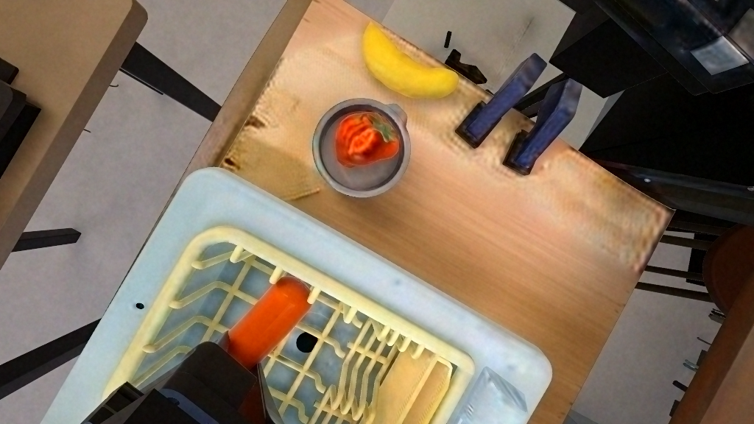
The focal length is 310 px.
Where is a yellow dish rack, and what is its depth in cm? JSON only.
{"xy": [424, 397], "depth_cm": 19.8}
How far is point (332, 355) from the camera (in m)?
0.242
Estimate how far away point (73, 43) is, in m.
0.264
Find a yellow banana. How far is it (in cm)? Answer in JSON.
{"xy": [375, 54], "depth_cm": 24.0}
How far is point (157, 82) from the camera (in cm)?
42.3
